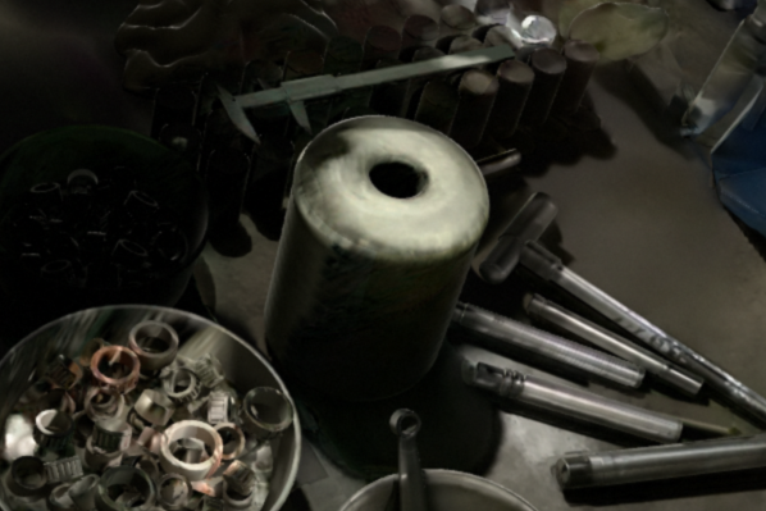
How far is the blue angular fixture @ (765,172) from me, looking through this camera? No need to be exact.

About 5 ft.

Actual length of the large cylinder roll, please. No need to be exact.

About 1 ft.

